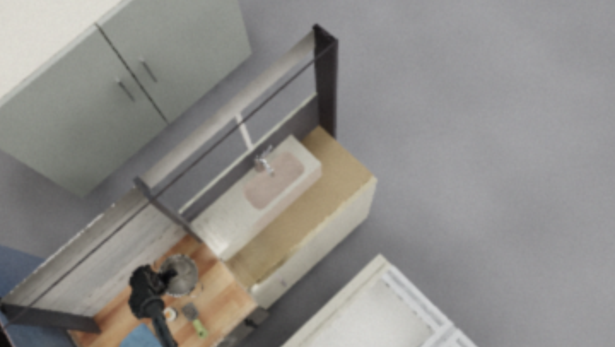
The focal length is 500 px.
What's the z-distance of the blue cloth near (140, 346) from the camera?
3.8 ft.

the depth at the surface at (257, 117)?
6.3 ft.

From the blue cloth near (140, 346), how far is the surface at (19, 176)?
3.7 ft.

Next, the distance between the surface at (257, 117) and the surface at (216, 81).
0.7 ft.

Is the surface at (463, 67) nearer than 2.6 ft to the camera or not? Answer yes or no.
No.

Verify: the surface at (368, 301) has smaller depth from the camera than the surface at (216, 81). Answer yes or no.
Yes.

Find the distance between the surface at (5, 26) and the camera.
4.1 ft.

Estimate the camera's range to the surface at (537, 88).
6.2 ft.

